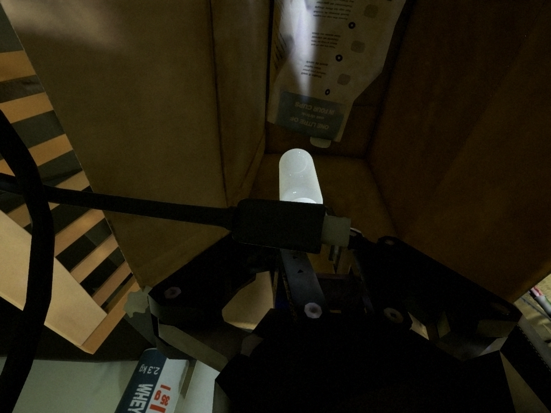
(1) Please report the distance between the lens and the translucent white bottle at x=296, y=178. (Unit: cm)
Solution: The translucent white bottle at x=296, y=178 sits about 18.5 centimetres away.
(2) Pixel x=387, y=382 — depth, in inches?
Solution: I'd say 2.5 inches.
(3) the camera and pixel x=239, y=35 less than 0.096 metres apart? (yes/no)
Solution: No
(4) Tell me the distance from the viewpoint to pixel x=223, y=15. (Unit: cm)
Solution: Maybe 13.7 centimetres.
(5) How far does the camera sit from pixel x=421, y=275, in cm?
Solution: 10.9 centimetres.
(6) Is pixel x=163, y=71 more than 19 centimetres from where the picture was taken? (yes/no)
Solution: No
